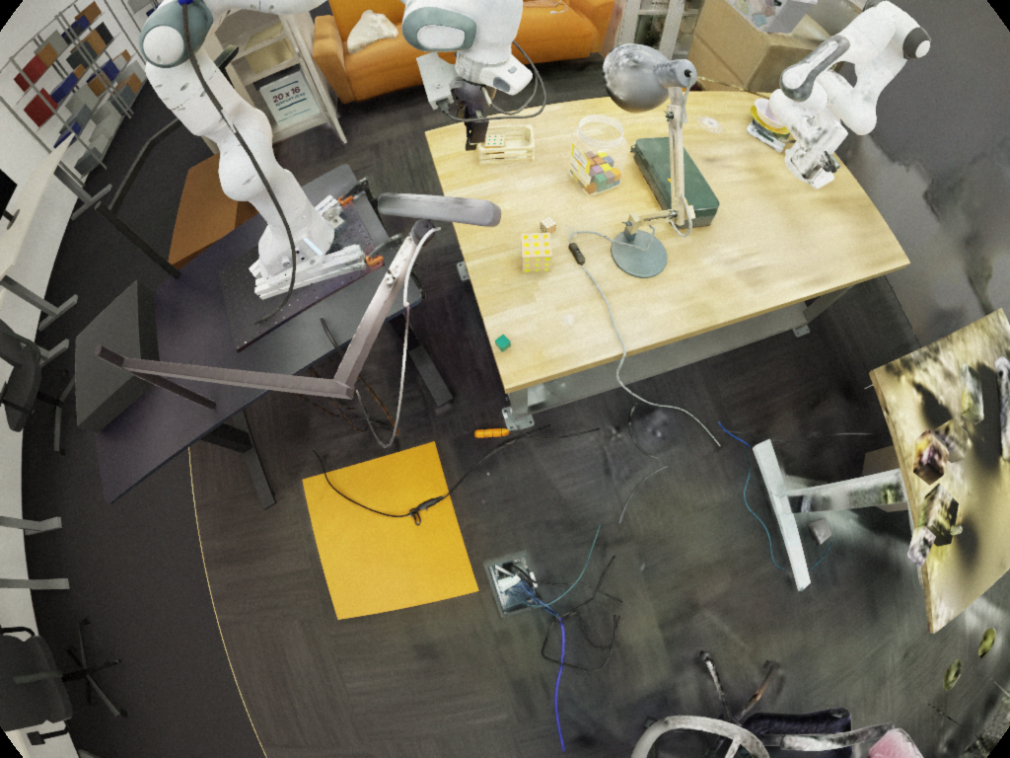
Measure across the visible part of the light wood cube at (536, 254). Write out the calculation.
Real size ≈ 9.5 cm
Endpoints: (535, 233), (537, 272)
Size in the image = √((537 − 535)² + (272 − 233)²) = 39 px
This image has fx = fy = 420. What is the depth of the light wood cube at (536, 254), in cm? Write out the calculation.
Distance = focal length × real size ÷ size in the image = 420 × 9.5 ÷ 39 = 102.3 cm
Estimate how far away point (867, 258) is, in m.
0.988
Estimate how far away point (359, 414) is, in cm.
166.0
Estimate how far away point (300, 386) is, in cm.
54.7
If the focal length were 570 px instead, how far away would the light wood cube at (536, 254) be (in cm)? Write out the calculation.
Distance = focal length × real size ÷ size in the image = 570 × 9.5 ÷ 39 = 138.8 cm
